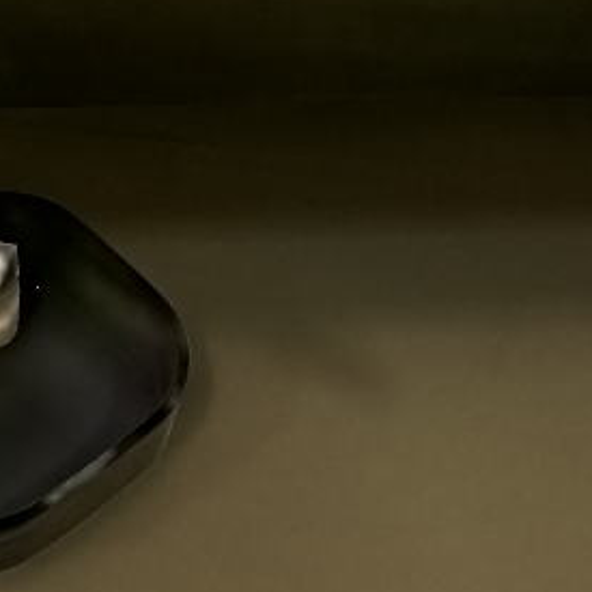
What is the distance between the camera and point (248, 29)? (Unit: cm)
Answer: 76.4 centimetres
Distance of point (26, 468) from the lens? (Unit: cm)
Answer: 67.0 centimetres
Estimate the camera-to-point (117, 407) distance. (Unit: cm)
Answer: 69.1 centimetres
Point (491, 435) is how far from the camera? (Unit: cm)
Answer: 71.1 centimetres
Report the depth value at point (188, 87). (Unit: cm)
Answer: 79.0 centimetres
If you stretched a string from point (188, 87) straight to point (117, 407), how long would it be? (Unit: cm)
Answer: 17.3 centimetres
